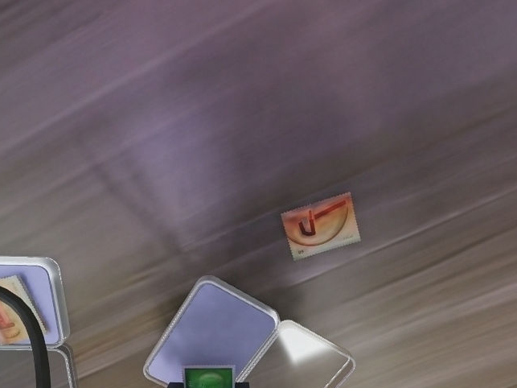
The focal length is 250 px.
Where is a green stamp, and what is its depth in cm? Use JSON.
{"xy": [201, 386], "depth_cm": 14.4}
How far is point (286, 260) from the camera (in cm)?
15.1
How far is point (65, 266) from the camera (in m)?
0.150
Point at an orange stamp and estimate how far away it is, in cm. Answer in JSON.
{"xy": [304, 225], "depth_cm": 14.5}
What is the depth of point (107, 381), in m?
0.172
